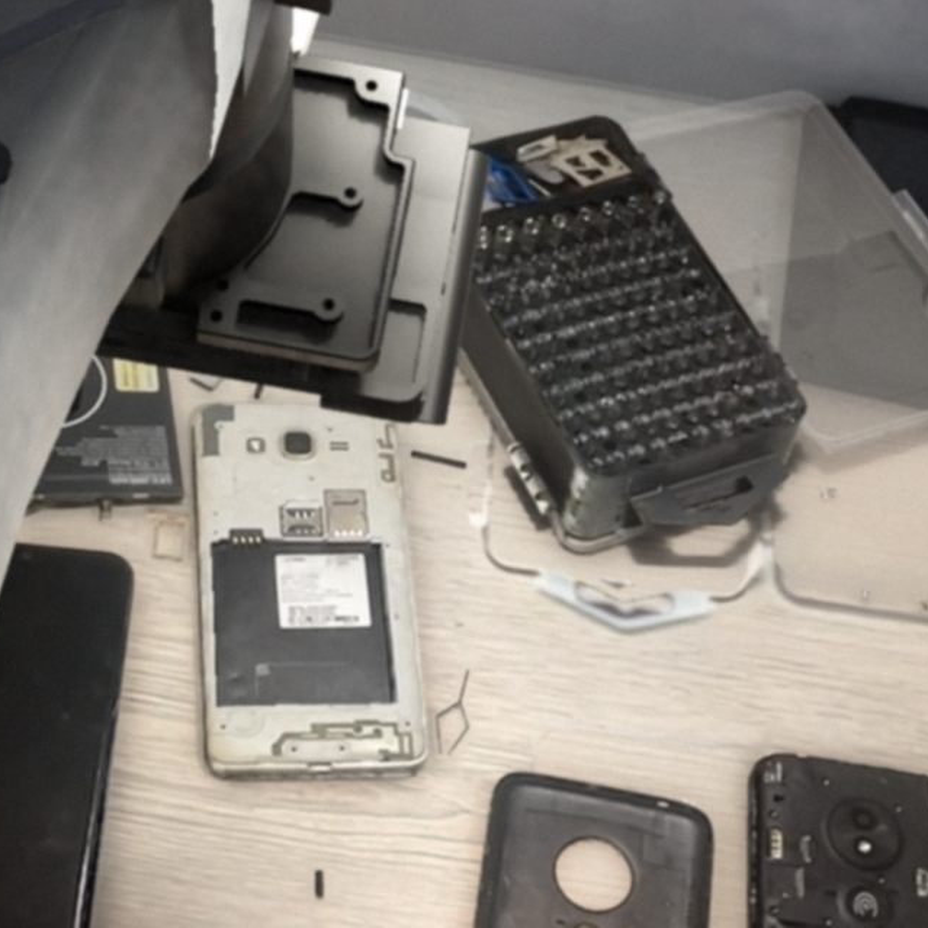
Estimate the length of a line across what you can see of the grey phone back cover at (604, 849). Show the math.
Actual size ≈ 7.5 cm
Edges: (483, 849), (714, 849)
Apparent size = 714 − 483 = 231 px
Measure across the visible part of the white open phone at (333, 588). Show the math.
Actual size ≈ 7.2 cm
Edges: (201, 594), (412, 586)
Apparent size = √((412 − 201)² + (594 − 586)²) = 211 px
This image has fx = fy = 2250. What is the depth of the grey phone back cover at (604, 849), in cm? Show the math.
Depth = focal length × actual size / apparent size = 2250 × 7.5 / 231 = 73.1 cm
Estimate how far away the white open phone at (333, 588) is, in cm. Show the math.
Depth = focal length × actual size / apparent size = 2250 × 7.2 / 211 = 76.8 cm
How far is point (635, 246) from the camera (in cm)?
84.3
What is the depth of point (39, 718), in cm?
71.6
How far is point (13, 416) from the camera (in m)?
0.23
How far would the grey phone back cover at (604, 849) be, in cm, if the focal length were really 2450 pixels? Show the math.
Depth = focal length × actual size / apparent size = 2450 × 7.5 / 231 = 79.5 cm
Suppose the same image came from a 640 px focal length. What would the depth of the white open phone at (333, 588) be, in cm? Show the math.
Depth = focal length × actual size / apparent size = 640 × 7.2 / 211 = 21.8 cm
